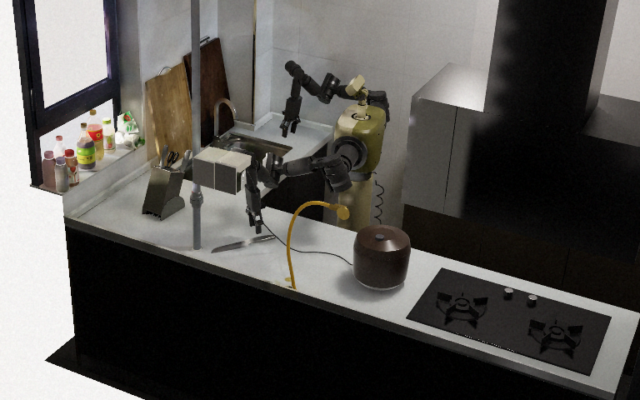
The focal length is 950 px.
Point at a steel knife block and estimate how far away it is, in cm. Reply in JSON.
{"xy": [157, 202], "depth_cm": 427.2}
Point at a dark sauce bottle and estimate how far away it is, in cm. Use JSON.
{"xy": [84, 160], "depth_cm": 433.9}
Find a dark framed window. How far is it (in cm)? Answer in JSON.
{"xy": [63, 50], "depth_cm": 414.3}
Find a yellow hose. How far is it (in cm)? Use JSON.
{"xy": [293, 283], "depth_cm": 383.7}
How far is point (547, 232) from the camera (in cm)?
319.1
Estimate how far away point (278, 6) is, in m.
5.05
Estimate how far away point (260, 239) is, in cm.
415.3
